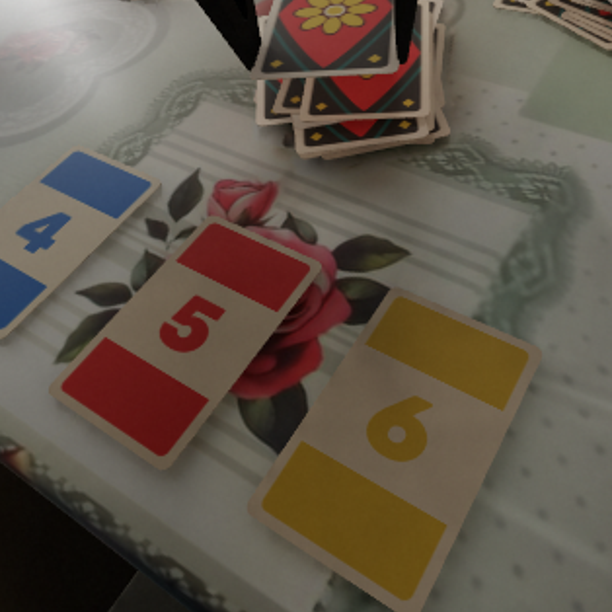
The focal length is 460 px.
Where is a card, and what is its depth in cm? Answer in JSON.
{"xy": [464, 382], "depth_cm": 14.0}
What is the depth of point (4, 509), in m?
0.966
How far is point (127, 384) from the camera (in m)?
0.149
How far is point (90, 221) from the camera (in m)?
0.184
